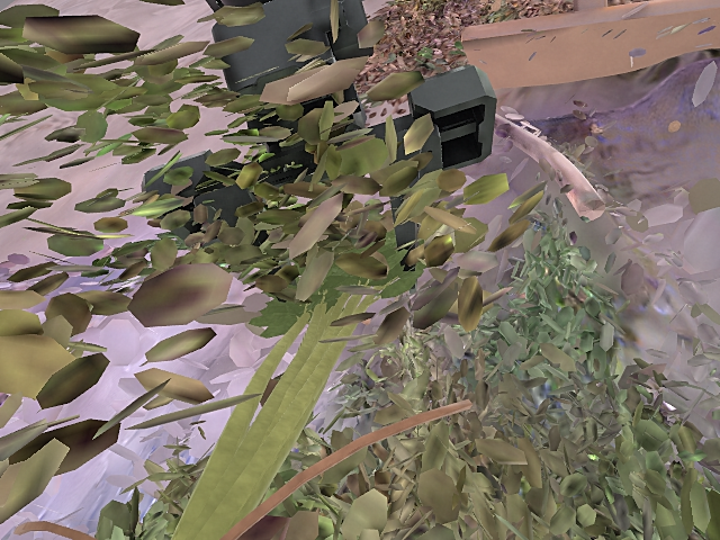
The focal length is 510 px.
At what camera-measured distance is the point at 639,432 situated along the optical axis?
323mm

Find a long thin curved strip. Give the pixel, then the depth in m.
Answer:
[586, 194], 0.568 m

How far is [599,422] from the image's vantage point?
0.39 metres

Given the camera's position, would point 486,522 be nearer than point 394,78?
No

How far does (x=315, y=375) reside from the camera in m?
0.13

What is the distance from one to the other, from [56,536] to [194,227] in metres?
0.47

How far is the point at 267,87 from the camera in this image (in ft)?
0.28

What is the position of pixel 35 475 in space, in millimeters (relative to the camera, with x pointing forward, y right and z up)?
(64, -41, -26)

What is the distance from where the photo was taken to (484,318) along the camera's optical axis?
21.83 inches

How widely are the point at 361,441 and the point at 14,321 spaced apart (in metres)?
0.08

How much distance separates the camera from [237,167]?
0.27 meters

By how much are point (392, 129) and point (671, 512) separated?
0.22 metres

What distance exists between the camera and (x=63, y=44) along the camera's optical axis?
0.10 meters

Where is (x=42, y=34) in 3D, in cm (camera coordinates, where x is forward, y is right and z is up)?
(9.5, -5.9, 4.4)

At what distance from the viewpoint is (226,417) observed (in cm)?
58.4

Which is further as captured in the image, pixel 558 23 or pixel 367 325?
pixel 558 23

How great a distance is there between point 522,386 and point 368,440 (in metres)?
0.36

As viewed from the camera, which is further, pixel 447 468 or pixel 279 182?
pixel 447 468
